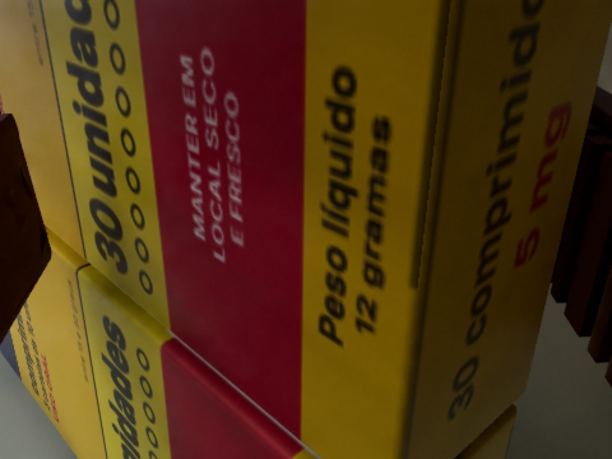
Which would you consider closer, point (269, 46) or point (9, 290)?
point (269, 46)

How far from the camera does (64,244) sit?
0.309 feet

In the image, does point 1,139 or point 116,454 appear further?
point 116,454

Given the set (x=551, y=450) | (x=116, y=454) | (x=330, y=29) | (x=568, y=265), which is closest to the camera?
(x=330, y=29)

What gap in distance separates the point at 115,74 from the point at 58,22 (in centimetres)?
1.4

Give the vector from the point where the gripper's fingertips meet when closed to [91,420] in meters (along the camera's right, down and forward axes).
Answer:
(-0.035, 0.040, 0.026)

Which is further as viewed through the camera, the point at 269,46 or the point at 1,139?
the point at 1,139

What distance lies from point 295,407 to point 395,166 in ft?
0.094

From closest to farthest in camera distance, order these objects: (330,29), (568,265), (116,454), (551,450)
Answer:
(330,29)
(568,265)
(116,454)
(551,450)

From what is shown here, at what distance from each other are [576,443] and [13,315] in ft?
0.362

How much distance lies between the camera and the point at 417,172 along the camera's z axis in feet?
0.124

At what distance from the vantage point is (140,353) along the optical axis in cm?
7.8

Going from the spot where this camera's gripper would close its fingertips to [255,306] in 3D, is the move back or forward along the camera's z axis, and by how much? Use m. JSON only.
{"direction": "back", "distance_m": 0.022}

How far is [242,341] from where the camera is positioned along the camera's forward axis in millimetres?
61

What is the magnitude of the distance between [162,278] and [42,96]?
0.032 metres

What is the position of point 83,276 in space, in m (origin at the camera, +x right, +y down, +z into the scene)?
(-0.032, 0.007, 0.087)

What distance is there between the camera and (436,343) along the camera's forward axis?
4.6 centimetres

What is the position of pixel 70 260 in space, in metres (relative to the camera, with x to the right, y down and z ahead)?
(-0.035, 0.005, 0.090)

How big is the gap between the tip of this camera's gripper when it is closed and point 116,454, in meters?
0.056

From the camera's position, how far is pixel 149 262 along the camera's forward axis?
72 millimetres

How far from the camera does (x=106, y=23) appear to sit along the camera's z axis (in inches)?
2.43

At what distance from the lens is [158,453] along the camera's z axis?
84mm

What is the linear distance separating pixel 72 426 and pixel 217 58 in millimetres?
94

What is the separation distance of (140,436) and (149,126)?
4.9cm

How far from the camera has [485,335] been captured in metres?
0.051

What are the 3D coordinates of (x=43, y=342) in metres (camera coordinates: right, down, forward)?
(-0.050, 0.022, 0.114)

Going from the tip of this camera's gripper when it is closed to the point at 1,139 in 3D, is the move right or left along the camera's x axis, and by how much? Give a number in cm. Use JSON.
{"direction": "left", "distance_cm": 3.2}
